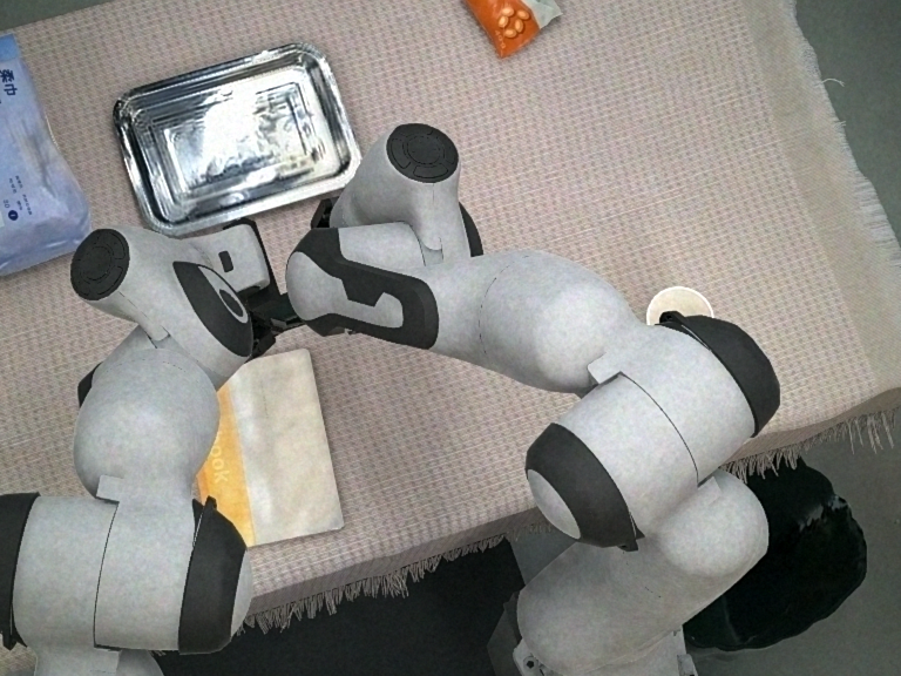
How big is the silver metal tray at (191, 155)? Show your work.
Physical span ~ 25.7 cm
Edges: (128, 170), (344, 107)
Span in the image = sqrt((344 - 128)**2 + (170 - 107)**2) = 225 px
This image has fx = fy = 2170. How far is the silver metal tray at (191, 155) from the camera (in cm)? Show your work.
Depth = focal length * physical span / span in the image = 2170 * 25.7 / 225 = 247.9 cm
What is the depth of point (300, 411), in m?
2.386
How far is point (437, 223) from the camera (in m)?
2.000
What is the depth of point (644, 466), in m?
1.669
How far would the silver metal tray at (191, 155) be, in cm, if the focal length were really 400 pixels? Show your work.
Depth = focal length * physical span / span in the image = 400 * 25.7 / 225 = 45.7 cm
